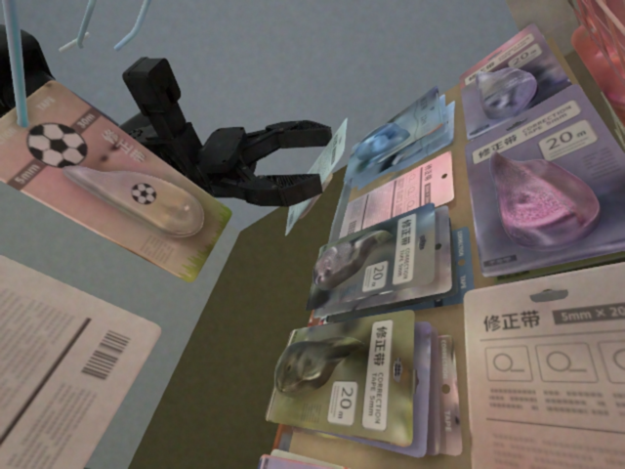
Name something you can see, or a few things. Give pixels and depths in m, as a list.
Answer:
- purple pack (541, 185): 0.188 m
- peg hook (9, 10): 0.131 m
- pink pack (82, 143): 0.224 m
- green pack (342, 358): 0.248 m
- blue pack (359, 159): 0.474 m

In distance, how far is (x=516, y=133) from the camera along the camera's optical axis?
248 millimetres

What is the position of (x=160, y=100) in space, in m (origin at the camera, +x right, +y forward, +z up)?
(-0.161, 0.322, 0.142)

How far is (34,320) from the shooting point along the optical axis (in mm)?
158

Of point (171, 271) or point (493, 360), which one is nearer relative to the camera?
point (493, 360)

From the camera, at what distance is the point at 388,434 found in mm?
190

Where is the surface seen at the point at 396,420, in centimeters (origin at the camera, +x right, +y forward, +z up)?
(5.3, 19.1, -11.7)

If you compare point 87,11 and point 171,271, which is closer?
point 171,271

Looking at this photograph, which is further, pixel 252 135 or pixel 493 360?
pixel 252 135

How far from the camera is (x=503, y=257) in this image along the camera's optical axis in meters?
0.20

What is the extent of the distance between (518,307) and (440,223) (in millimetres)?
126

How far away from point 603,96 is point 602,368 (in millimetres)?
422

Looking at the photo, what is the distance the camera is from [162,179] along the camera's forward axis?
257mm

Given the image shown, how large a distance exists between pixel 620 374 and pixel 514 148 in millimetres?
177

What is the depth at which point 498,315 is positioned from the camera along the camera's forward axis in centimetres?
16.7

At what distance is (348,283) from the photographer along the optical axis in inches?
11.84

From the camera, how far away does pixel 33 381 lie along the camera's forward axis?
0.15 meters

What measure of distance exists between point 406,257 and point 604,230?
5.00 inches
